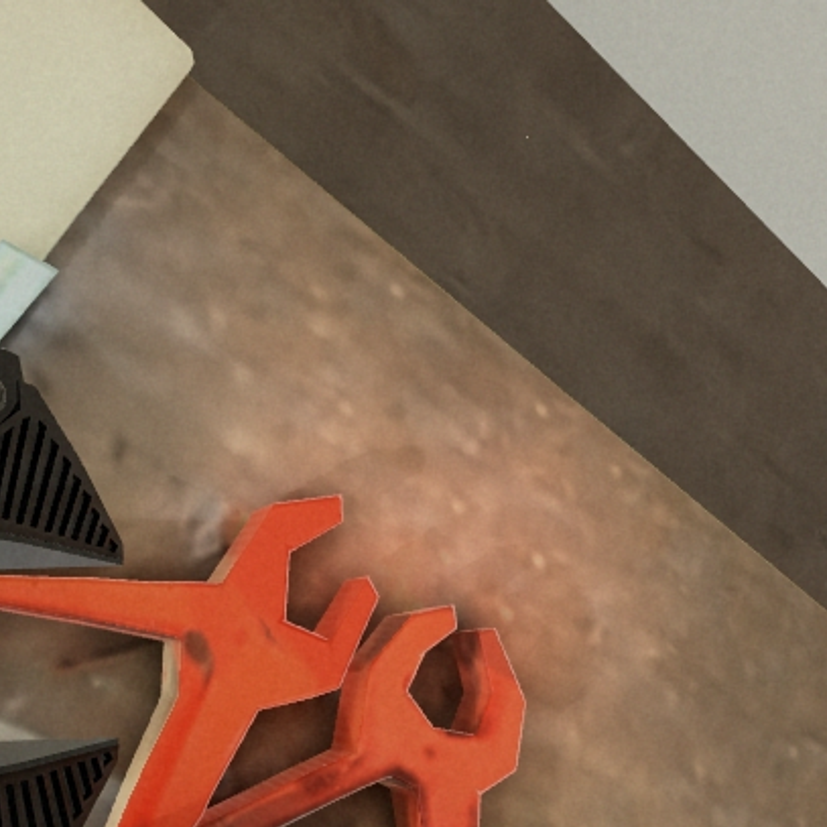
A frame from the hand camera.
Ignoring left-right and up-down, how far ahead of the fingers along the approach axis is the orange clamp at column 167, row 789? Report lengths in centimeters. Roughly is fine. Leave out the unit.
9
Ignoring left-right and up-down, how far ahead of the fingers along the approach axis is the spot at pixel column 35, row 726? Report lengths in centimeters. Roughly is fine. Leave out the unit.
9
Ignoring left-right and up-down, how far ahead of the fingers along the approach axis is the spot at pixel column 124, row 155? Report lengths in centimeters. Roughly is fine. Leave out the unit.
11
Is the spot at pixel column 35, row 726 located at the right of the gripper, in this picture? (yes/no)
No
